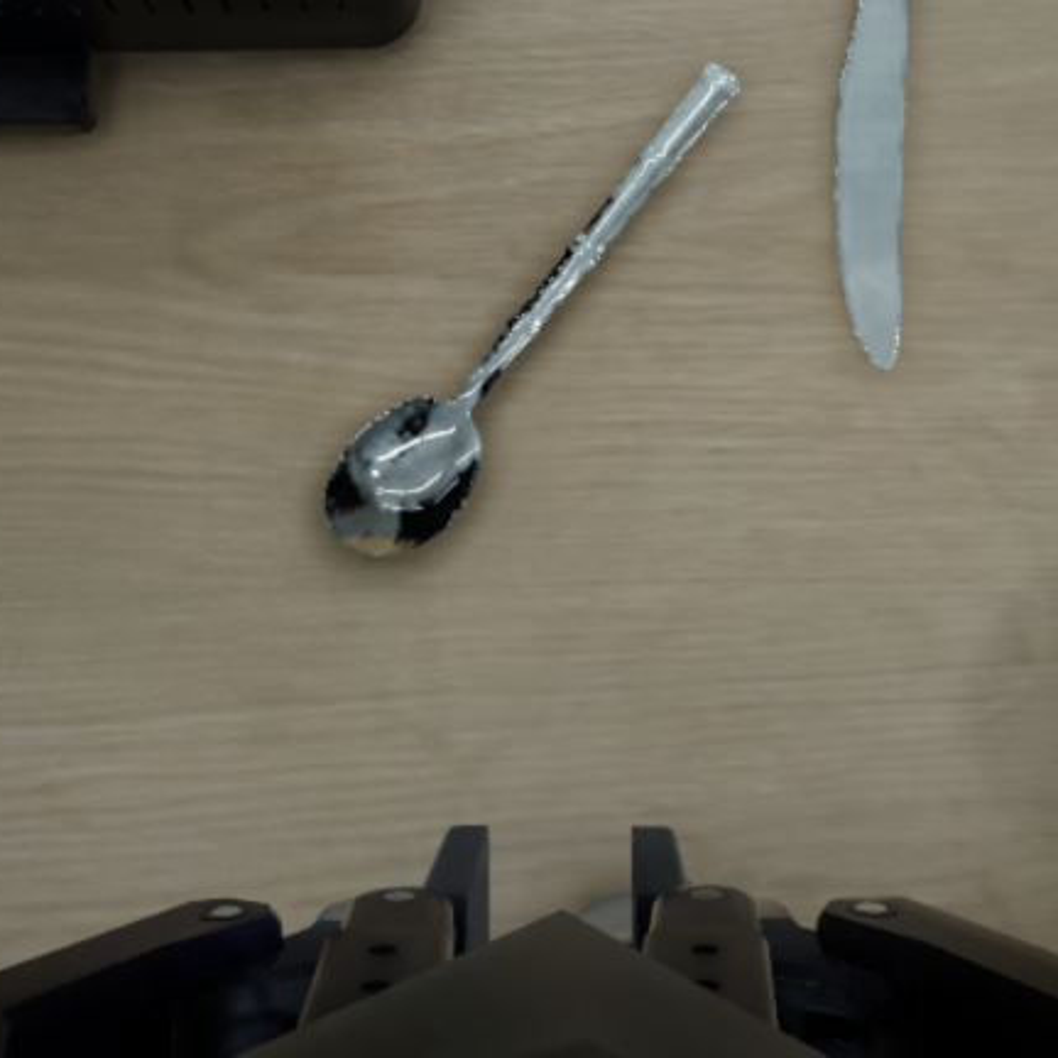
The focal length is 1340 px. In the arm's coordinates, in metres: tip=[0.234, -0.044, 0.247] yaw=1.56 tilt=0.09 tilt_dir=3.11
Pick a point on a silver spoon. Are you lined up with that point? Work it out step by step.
Silver spoon: at (422, 461)
Going straight down, the gripper lands at: (572, 775)
Offset right in the image ~ -0.042 m
Offset up in the image ~ 0.087 m
Image right, in the arm's axes = (cos(yaw), sin(yaw)) = (cos(1.56), sin(1.56)) = (0.011, 1.000)
Image up, in the arm's axes = (-sin(yaw), cos(yaw)) = (-1.000, 0.011)
Move = offset right * image right + offset up * image up = -0.042 * (0.011, 1.000) + 0.087 * (-1.000, 0.011) = (-0.087, -0.041) m
New position = tip + move = (0.234, -0.044) + (-0.087, -0.041) = (0.147, -0.085) m
Length of the move = sqrt((-0.087)**2 + (-0.041)**2) = 0.096 m
Lined up (within 0.02 m)? 0.096 >= 0.02, so no
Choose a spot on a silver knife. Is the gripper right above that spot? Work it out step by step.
Silver knife: at (858, 202)
Going straight down, the gripper lands at: (572, 775)
Offset right in the image ~ 0.080 m
Offset up in the image ~ 0.160 m
Image right, in the arm's axes = (cos(yaw), sin(yaw)) = (cos(1.56), sin(1.56)) = (0.011, 1.000)
Image up, in the arm's axes = (-sin(yaw), cos(yaw)) = (-1.000, 0.011)
Move = offset right * image right + offset up * image up = 0.080 * (0.011, 1.000) + 0.160 * (-1.000, 0.011) = (-0.159, 0.082) m
New position = tip + move = (0.234, -0.044) + (-0.159, 0.082) = (0.075, 0.038) m
Length of the move = sqrt((-0.159)**2 + 0.082**2) = 0.179 m
Lined up (within 0.02 m)? 0.179 >= 0.02, so no
